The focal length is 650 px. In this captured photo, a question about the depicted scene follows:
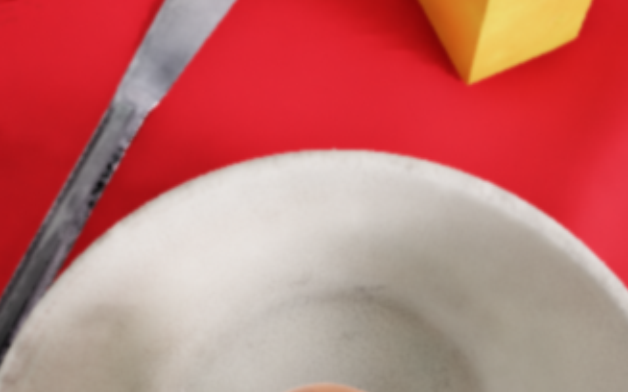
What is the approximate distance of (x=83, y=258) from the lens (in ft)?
0.372

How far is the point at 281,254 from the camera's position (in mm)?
146

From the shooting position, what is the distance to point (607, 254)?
0.526 ft

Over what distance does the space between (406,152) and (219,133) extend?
0.048 metres

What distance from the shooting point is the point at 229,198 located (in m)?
0.120

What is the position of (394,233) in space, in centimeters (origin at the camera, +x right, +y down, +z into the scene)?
(1.7, 0.8, 13.8)

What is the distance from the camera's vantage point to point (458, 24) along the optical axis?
0.155m

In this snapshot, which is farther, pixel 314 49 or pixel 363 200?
pixel 314 49

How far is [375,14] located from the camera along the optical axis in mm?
171

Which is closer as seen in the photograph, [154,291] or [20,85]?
[154,291]

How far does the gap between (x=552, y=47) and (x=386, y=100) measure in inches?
1.73

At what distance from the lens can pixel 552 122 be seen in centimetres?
16.3

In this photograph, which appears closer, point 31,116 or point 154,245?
point 154,245

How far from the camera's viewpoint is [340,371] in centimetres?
15.4

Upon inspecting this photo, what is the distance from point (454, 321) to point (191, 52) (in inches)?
3.69

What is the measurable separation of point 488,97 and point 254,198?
0.076 metres

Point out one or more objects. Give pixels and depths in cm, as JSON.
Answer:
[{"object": "silver table knife", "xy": [189, 6], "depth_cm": 16.9}]

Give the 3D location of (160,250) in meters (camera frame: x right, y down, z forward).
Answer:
(-0.029, 0.011, 0.124)
